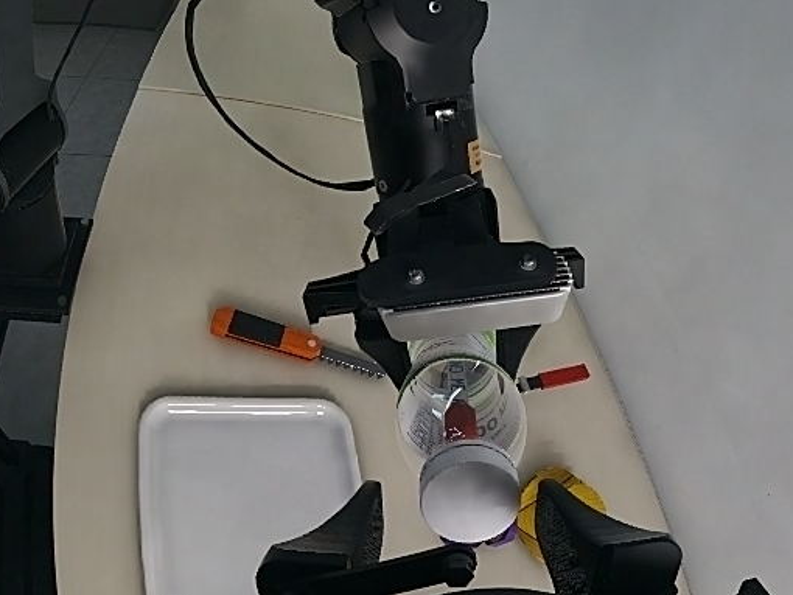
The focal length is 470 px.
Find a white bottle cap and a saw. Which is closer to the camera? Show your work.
White bottle cap: pixel (475, 474), depth ≈ 16.9 cm
Saw: pixel (265, 340), depth ≈ 44.2 cm
Compare the depths: 16.9 < 44.2
Answer: white bottle cap
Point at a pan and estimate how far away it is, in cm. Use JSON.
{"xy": [576, 376], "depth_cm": 56.0}
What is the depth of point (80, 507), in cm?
29.3
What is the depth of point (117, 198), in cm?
46.5
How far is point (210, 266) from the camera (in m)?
0.479
